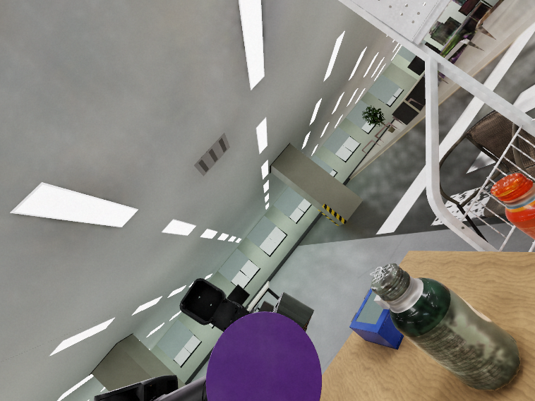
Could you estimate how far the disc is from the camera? About 134 millimeters
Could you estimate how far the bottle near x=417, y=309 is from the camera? About 234 millimeters
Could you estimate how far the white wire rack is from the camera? About 447 millimeters
